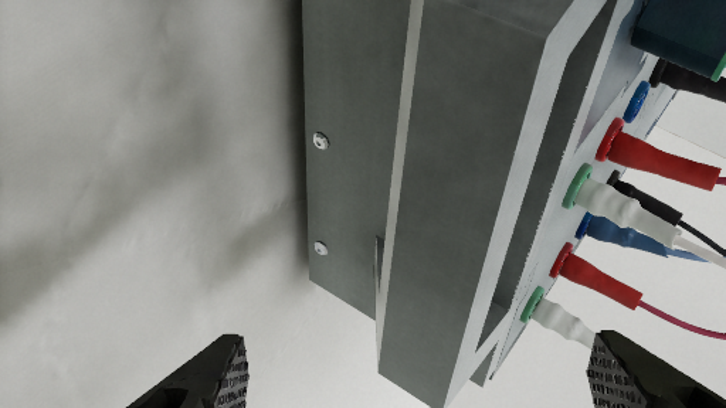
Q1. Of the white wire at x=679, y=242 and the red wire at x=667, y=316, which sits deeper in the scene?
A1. red wire

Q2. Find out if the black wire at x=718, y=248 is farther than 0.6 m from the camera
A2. No

